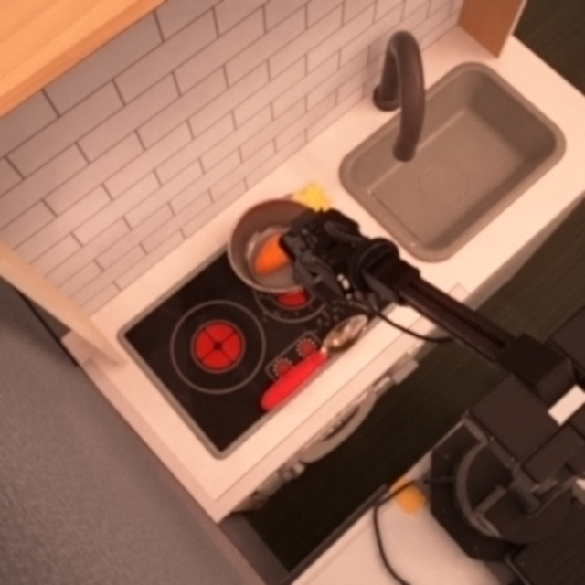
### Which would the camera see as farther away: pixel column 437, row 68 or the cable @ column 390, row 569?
pixel column 437, row 68

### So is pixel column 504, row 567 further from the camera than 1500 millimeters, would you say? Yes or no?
no

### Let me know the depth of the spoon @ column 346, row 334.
801 millimeters

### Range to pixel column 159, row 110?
603 millimeters

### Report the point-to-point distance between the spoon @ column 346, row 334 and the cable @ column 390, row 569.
262 millimeters

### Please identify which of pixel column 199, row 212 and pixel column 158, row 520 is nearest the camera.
pixel column 158, row 520

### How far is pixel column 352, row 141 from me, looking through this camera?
887 millimeters

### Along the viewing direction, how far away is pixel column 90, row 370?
802 millimeters

